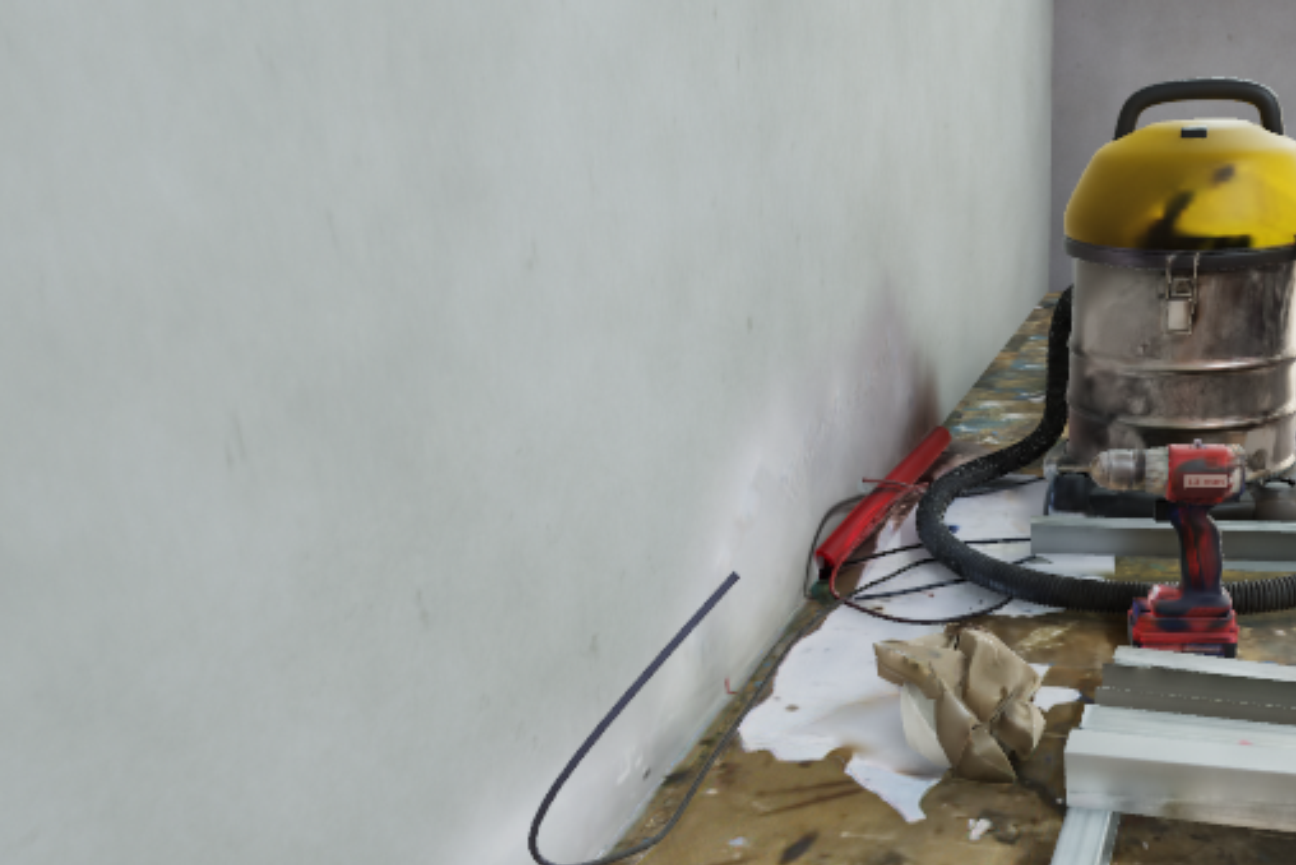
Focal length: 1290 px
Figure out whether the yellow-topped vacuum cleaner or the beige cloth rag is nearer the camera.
It looks like the beige cloth rag is nearer.

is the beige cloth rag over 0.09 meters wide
yes

